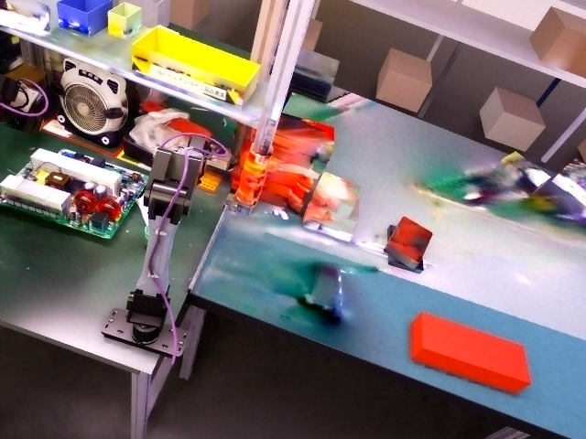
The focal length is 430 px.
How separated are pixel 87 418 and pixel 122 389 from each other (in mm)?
147

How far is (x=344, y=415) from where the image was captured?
182.5cm

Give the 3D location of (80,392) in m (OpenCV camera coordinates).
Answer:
(-0.793, 0.647, 1.613)

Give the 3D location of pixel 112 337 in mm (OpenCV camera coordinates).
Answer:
(-431, 283, 1033)

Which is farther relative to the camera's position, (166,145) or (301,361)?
(301,361)

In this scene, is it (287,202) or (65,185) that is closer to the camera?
(65,185)

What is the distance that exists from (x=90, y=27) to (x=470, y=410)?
1.523 metres

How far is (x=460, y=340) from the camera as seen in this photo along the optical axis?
1224 millimetres

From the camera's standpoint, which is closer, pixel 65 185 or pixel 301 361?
pixel 65 185

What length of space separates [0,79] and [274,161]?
77.4cm

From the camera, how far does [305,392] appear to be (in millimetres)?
1845

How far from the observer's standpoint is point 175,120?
145.8cm

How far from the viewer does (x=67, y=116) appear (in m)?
1.440

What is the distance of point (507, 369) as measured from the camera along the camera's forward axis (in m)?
1.202

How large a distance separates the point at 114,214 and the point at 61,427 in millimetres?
873

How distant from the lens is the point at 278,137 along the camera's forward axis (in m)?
1.337

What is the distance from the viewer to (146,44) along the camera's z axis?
1.212 m
